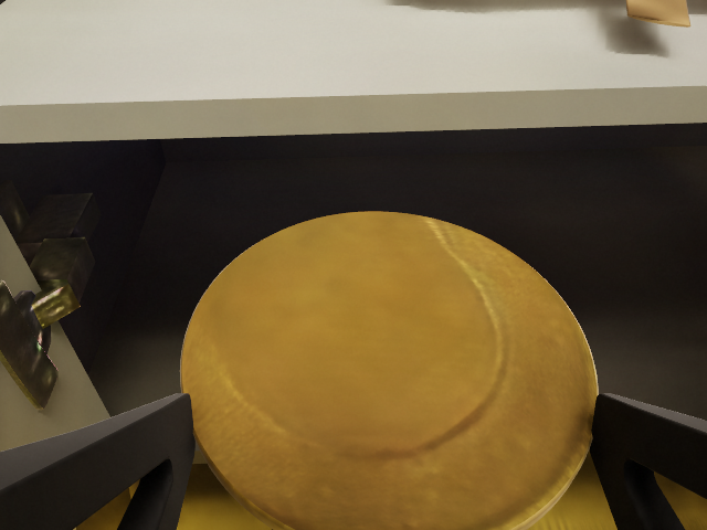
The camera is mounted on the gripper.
Taking depth into account, the surface at <327, 123> and the brown coaster at pixel <430, 315> are 9.2 cm apart.
The estimated distance from the surface at <105, 382> to the surface at <456, 396> is 28.6 cm.
Looking at the brown coaster at pixel <430, 315> and the surface at <24, 316>, the one further back is the surface at <24, 316>.
The camera sees the surface at <14, 415> at a depth of 23.1 cm.
From the lens, the surface at <382, 460> is about 11.5 cm away.
